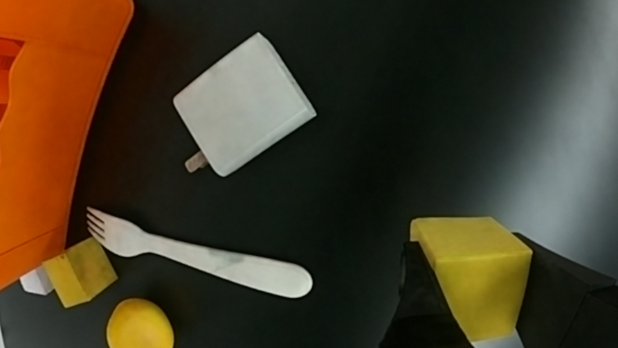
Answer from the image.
the white charger plug_width (meters) = 0.053
depth reading for the white charger plug (meters) = 0.132
